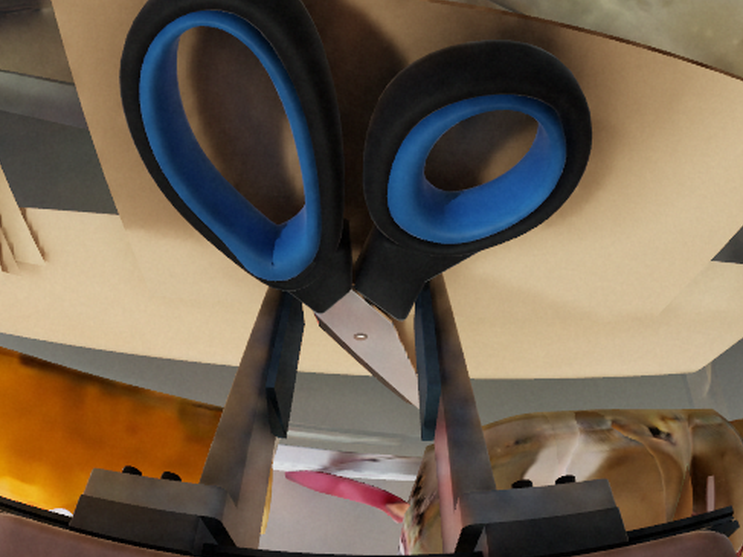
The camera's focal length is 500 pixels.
What depth does the camera see the surface at (720, 486) at in m?

0.249

How far ahead of the fingertips, along the approach axis, is the surface at (98, 414) in m?

0.026

State the lateral offset of the surface at (720, 486) with respect to the gripper tips. Use m.

right: 0.230

Is the surface at (594, 470) at a distance of less than 0.091 m from the tips of the gripper fingers?

No.

How should I move, left or right, to get my gripper in line with the surface at (98, 414)?

left

